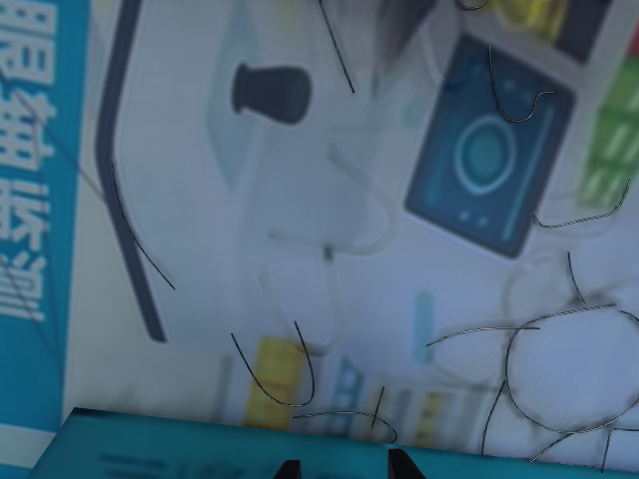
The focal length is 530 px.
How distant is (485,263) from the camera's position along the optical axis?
18.4 centimetres

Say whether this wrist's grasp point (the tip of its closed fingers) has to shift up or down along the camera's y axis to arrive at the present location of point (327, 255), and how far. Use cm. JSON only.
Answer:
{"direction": "up", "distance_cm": 4.3}

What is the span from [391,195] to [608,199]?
7.2cm

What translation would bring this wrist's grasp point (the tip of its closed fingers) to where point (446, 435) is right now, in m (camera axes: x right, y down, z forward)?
(0.044, 0.027, 0.097)

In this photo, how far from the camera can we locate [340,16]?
0.527ft

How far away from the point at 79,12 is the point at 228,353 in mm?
122

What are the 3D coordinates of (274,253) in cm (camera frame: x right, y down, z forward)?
(-1.6, 0.5, 18.3)

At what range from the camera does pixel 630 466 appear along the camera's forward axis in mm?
210

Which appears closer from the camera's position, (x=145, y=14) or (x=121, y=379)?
(x=145, y=14)

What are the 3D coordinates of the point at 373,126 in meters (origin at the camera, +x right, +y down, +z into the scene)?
(0.017, -0.036, 0.170)

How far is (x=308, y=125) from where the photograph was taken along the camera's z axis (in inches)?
6.70

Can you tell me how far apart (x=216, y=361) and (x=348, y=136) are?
9.5 centimetres

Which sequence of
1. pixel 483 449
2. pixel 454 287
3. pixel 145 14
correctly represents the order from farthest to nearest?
pixel 483 449, pixel 454 287, pixel 145 14

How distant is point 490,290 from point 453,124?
6.0 cm

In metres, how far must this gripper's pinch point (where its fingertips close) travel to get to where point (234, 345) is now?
0.093

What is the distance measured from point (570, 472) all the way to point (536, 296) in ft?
0.239

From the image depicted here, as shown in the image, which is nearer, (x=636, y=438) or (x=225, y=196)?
(x=225, y=196)

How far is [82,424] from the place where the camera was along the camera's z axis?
0.631 ft

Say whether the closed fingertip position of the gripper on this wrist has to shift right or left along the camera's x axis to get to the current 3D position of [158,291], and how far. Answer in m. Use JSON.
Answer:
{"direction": "left", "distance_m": 0.062}

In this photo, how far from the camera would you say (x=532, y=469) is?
0.202m

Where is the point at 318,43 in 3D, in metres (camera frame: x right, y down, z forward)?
(0.000, -0.060, 0.163)

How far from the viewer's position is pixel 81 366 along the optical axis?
0.644ft

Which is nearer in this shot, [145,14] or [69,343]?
[145,14]

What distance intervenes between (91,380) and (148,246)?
0.059 metres

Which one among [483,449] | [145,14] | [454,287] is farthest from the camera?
[483,449]

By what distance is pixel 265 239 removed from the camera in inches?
7.15

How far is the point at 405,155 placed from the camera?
17.3 centimetres
